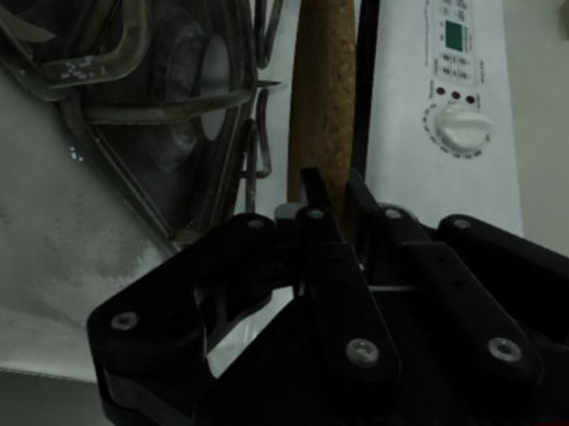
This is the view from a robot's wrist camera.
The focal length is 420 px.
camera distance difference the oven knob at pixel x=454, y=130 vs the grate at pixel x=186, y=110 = 0.275m
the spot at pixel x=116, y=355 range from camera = 0.077m
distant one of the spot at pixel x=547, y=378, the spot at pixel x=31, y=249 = the spot at pixel x=31, y=249
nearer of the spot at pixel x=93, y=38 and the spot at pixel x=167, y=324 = the spot at pixel x=167, y=324
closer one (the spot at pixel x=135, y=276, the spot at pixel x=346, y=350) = the spot at pixel x=346, y=350
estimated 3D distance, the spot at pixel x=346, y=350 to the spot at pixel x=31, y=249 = 0.099m
